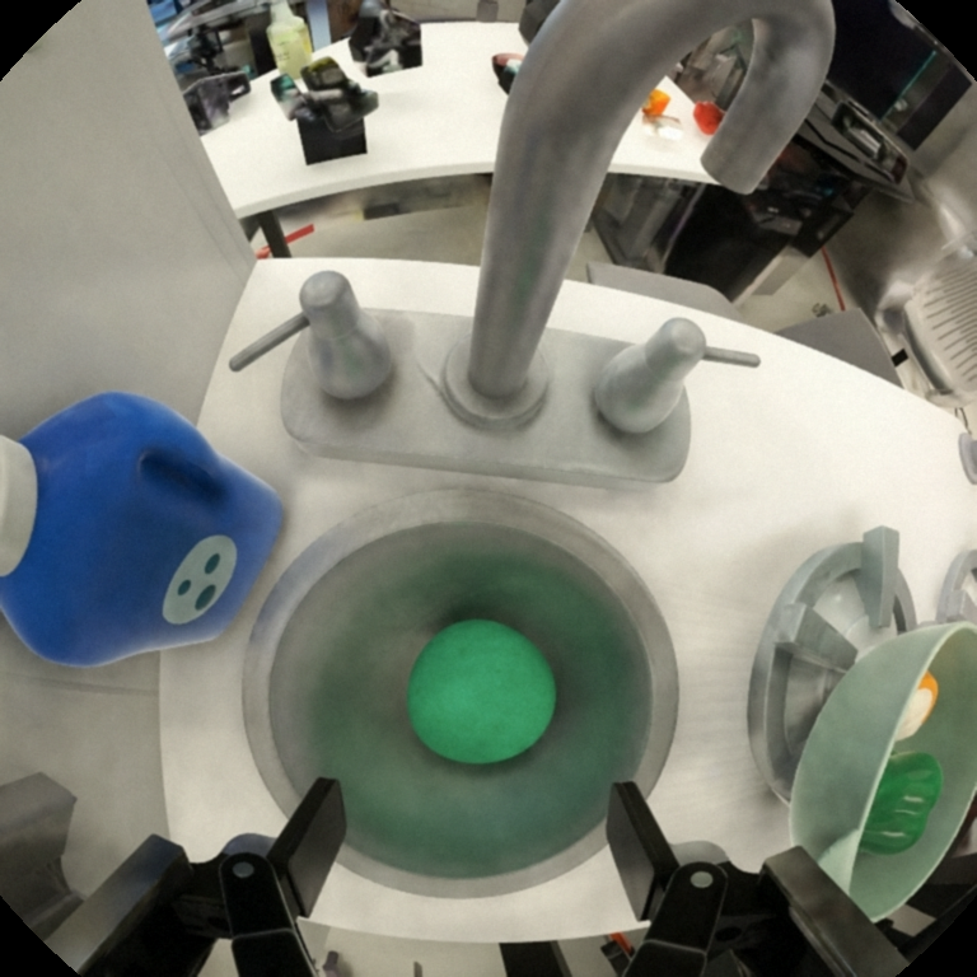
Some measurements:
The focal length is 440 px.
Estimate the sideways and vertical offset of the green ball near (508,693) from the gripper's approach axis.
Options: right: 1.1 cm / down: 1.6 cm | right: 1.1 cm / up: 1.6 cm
right: 1.1 cm / up: 1.6 cm
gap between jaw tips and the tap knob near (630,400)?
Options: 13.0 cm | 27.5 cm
13.0 cm
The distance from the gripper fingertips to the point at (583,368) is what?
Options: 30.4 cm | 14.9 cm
14.9 cm
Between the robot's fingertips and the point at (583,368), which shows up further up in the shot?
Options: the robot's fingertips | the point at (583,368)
the point at (583,368)
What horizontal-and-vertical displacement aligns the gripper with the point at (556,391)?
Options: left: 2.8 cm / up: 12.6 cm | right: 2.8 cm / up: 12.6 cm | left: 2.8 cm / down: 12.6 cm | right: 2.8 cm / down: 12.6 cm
right: 2.8 cm / up: 12.6 cm
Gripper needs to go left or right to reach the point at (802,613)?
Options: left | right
right
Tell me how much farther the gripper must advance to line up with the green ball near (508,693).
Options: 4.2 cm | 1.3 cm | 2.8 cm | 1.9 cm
4.2 cm
